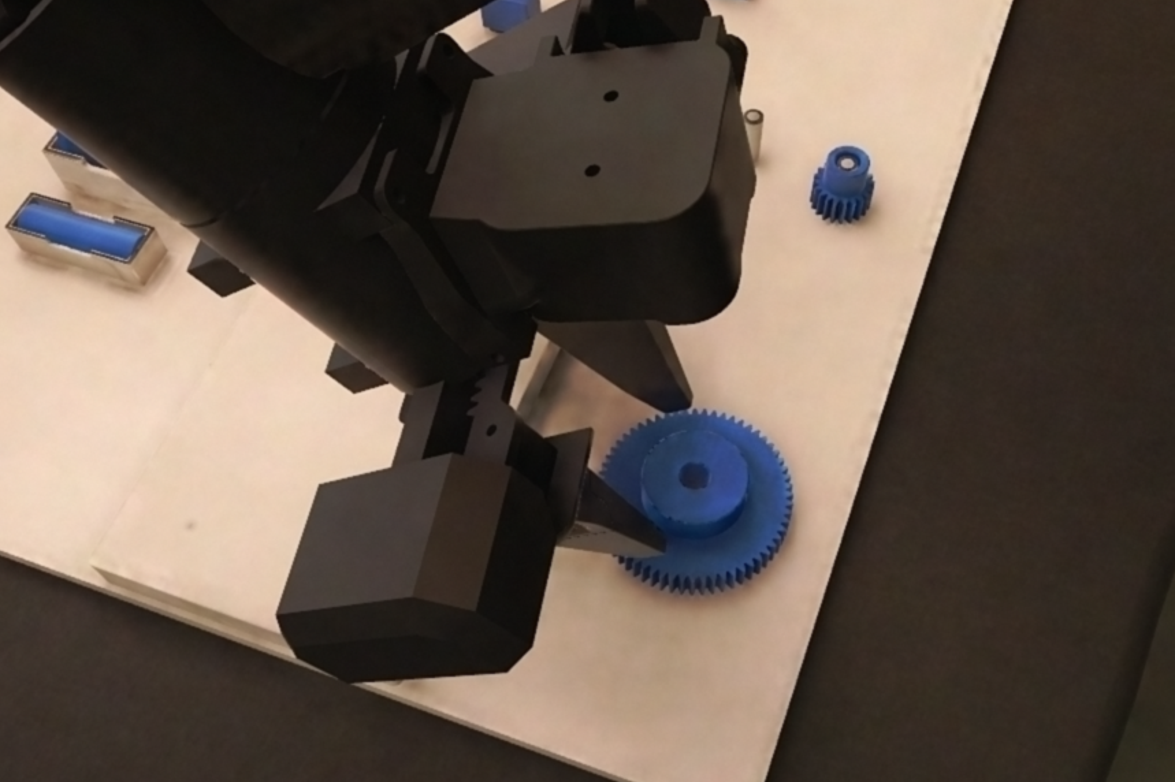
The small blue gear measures 0.022 m across.
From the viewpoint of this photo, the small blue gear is 0.406 m away.
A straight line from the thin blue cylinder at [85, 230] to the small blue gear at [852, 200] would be 0.278 m long.
